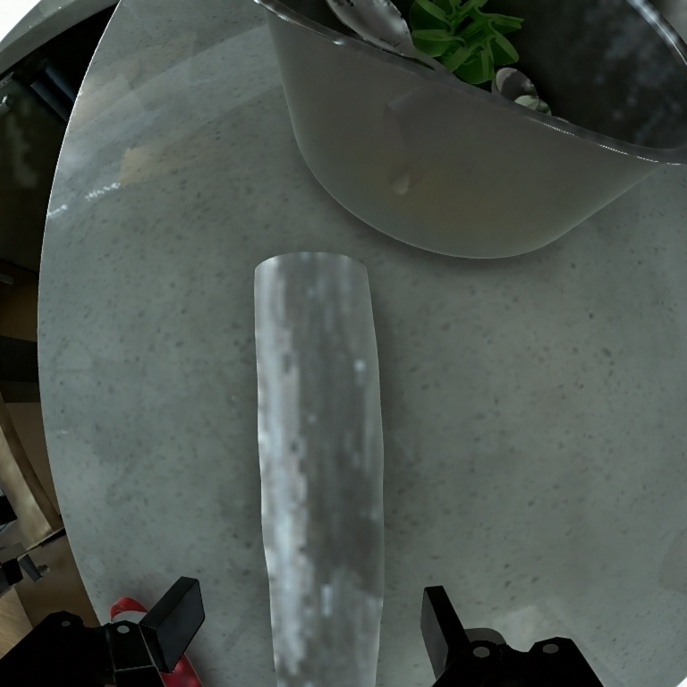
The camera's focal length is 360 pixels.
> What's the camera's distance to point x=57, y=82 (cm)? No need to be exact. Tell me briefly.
Looking through the camera, point x=57, y=82 is about 33 centimeters away.
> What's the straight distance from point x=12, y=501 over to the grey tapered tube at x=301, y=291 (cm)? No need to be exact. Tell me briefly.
The estimated distance from the grey tapered tube at x=301, y=291 to point x=12, y=501 is 54 centimeters.
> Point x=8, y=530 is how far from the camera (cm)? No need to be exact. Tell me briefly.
The z-distance from the camera to point x=8, y=530 is 30 centimeters.
